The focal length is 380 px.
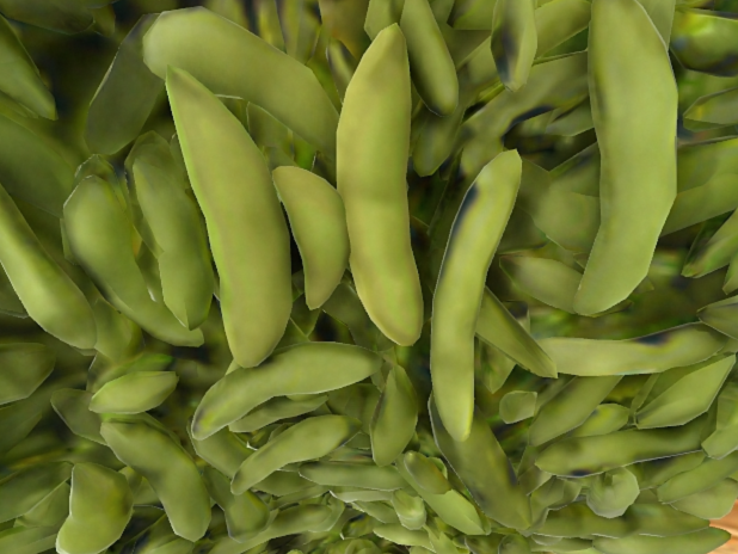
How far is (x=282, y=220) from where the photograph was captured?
0.071 metres

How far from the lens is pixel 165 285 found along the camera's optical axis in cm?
7.8

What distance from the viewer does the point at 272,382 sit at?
78 millimetres

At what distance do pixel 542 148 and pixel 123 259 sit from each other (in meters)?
0.094

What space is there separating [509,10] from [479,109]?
1.8 cm

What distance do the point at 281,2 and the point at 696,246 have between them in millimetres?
100

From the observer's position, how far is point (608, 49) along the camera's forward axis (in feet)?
0.212

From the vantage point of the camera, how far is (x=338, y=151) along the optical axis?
70 mm

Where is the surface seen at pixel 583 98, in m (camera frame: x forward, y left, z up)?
(0.076, -0.042, 0.035)

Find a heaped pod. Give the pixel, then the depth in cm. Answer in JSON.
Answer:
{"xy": [641, 447], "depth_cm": 7.9}

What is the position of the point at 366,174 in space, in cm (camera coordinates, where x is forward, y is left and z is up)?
(6.8, 0.1, 1.8)

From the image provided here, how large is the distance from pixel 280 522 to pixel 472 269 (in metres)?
0.122

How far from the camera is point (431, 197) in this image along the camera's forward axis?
0.093 metres

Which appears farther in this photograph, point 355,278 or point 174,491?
point 174,491

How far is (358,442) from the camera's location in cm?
10.5

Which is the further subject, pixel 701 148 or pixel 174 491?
pixel 174 491

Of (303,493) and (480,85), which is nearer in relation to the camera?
(480,85)

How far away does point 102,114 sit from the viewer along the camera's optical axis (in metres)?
0.077
